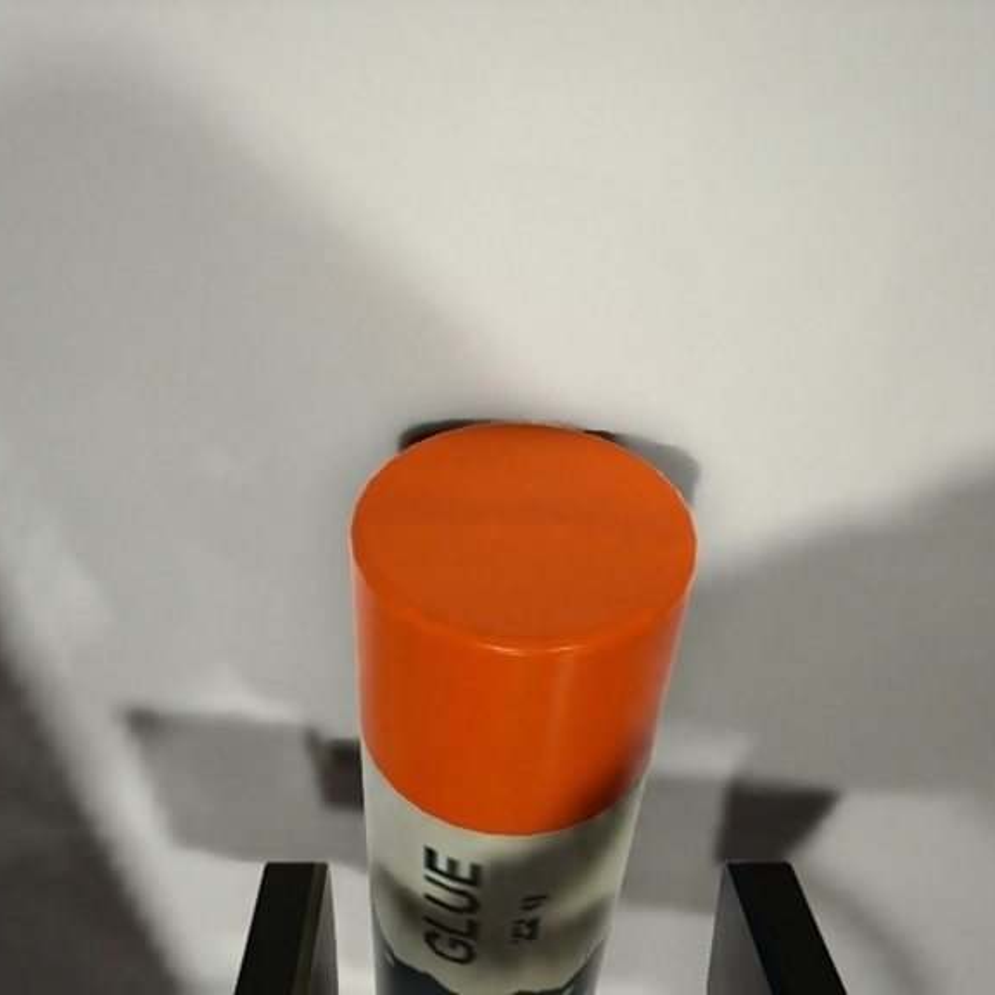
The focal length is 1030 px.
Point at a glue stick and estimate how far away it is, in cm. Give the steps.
Position in the image: (481, 778)
Edge pixels: (359, 709), (662, 709)
Size in pixels = 662 − 359 = 303 px
True size ≈ 2.4 cm
Distance from the camera = focal length × true size ÷ size in pixels = 1030 × 2.4 ÷ 303 = 8.2 cm
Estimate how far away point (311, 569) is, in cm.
10.2
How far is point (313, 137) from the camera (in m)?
0.07
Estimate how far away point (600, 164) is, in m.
0.07
